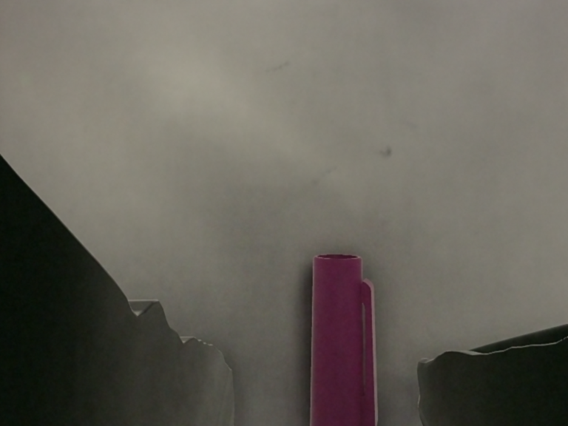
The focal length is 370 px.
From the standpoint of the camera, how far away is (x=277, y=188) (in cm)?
8.8

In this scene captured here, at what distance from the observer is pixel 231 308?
8.8 cm

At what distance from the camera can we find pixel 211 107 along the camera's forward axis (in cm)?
8.8

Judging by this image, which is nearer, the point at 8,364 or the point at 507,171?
the point at 8,364

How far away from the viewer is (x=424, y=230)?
0.087 meters

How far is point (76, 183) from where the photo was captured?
89 millimetres

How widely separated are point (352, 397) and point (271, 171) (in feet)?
0.174

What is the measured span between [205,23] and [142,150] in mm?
34

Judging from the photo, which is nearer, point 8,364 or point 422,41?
point 8,364

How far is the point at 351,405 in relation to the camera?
0.252ft

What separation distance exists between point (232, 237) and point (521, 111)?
0.246 ft

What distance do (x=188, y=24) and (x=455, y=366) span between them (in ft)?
0.302

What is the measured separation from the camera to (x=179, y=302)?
89 mm

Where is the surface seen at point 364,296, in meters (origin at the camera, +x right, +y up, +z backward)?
(0.017, -0.018, -0.078)

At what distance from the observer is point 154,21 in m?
0.088

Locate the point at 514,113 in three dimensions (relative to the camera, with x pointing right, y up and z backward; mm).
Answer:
(55, 24, -87)
